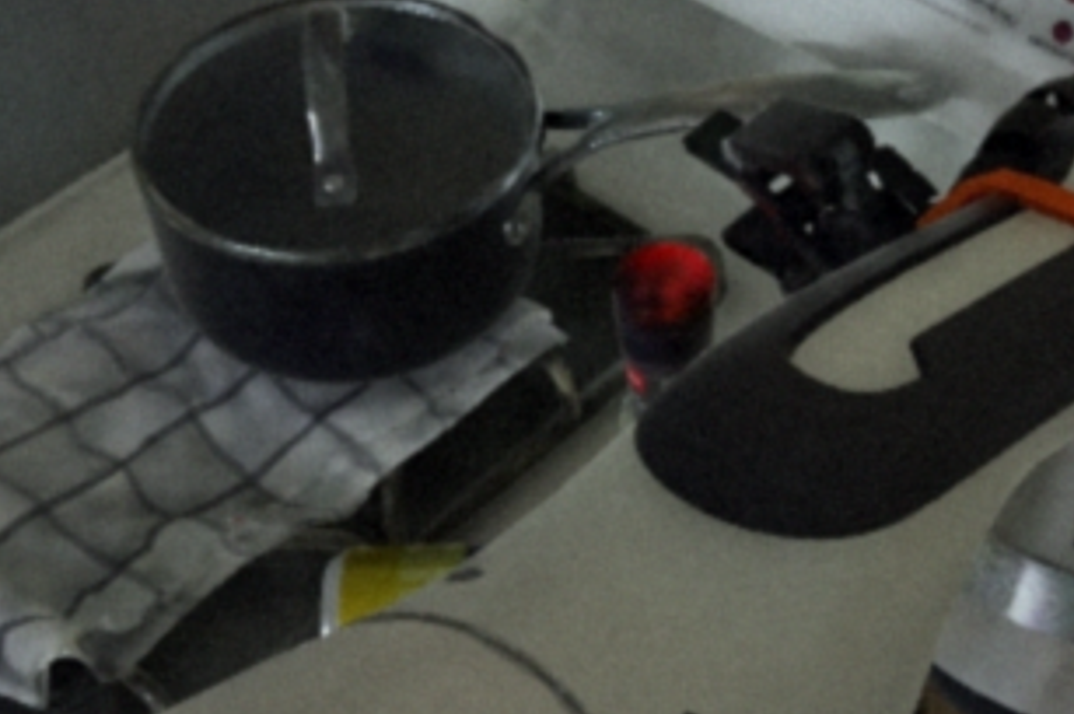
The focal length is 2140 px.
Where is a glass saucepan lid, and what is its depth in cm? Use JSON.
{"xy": [295, 169], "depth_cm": 86.0}
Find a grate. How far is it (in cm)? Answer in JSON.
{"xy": [533, 453], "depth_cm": 92.9}
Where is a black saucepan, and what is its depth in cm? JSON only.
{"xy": [439, 274], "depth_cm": 86.7}
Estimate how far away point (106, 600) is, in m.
0.826
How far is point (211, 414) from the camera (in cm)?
89.8
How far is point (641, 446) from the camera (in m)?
0.427
